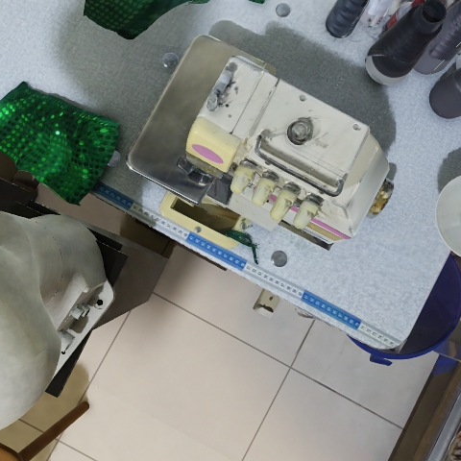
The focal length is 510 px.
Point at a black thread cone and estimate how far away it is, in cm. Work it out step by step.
Position in the image: (392, 58)
Edge pixels: (392, 26), (421, 55)
Span in the image = sqrt((421 - 392)^2 + (55 - 26)^2) = 41 px
Actual span ≈ 5.9 cm
Distance = focal length * actual span / span in the image = 510 * 5.9 / 41 = 73.4 cm
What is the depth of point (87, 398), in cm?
150.0
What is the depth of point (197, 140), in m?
0.598
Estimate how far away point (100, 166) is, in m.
0.774
